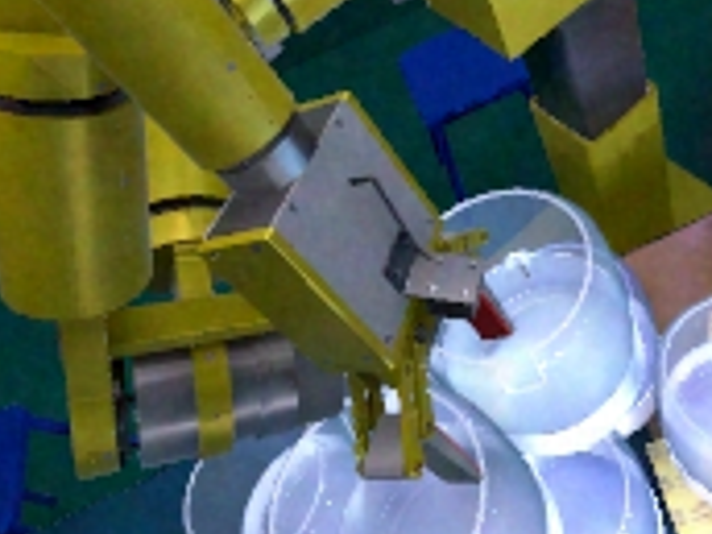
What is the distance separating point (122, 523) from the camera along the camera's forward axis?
1.074m

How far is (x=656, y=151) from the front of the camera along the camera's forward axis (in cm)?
103.2

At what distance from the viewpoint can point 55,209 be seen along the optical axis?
13.29 inches

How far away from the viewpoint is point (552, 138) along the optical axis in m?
1.039

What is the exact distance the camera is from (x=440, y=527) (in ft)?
2.175

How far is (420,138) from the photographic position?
7.298 ft

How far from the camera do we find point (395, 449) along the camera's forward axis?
0.358m

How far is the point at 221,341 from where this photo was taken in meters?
0.441

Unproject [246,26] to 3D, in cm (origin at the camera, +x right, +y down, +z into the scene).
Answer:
(-8.7, -21.5, 64.3)

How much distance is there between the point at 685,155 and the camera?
5.841 ft
